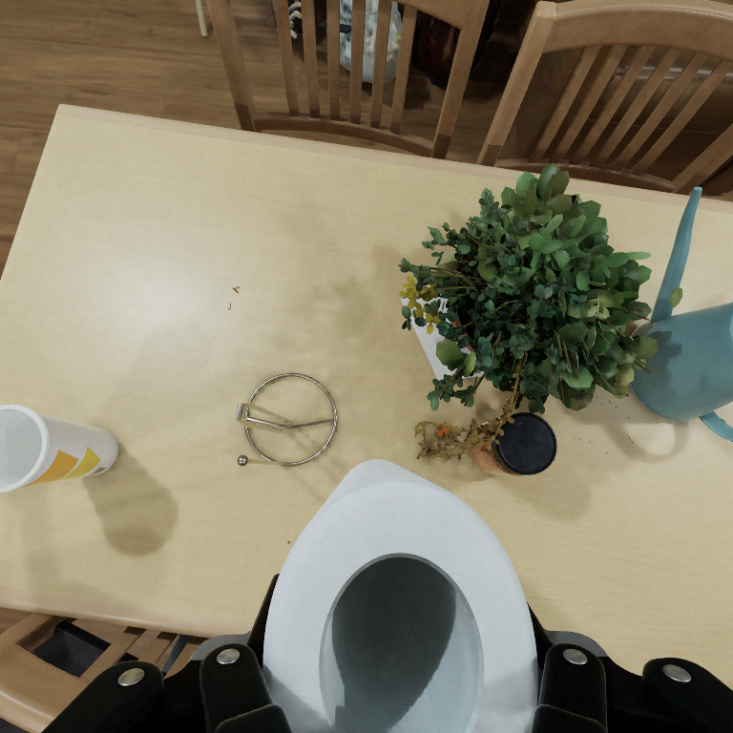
> camera to the white cup at (36, 452) distance pls
1. 31.7 centimeters
2. 103.0 centimeters
3. 57.1 centimeters
3.
> the depth at the paper towel holder at (240, 407)?
1. 38.4 centimeters
2. 19.8 centimeters
1.
> What is the direct line distance between pixel (455, 87) and the potted green plant at (543, 259)?
1. 52.5 centimeters
2. 76.6 centimeters
1.
